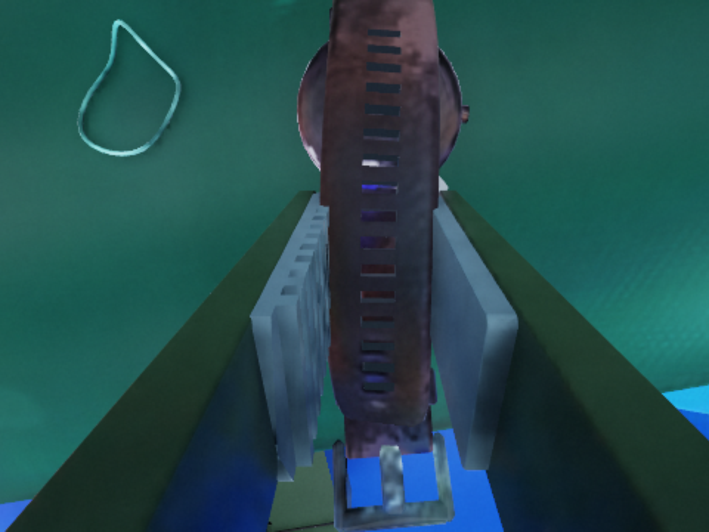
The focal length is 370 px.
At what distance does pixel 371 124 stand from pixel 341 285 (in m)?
0.03

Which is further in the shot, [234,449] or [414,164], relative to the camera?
[414,164]

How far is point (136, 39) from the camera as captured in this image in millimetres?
148

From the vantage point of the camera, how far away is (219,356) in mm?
30

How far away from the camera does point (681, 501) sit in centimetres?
1.9

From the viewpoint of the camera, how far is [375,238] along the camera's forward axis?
9.9 cm

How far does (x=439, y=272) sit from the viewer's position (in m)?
0.06

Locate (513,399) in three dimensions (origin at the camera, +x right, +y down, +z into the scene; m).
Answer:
(0.016, 0.013, 0.037)

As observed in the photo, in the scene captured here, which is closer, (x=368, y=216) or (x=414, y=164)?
(x=414, y=164)

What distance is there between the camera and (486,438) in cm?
4.2

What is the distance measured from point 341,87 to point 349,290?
3.8 centimetres

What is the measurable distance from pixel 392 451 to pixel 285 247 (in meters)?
0.06

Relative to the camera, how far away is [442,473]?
88 mm

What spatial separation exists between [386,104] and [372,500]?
132.4 centimetres

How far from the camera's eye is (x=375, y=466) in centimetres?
112.3

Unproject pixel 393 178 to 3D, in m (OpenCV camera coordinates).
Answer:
(0.007, -0.016, 0.067)

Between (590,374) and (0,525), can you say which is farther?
(0,525)
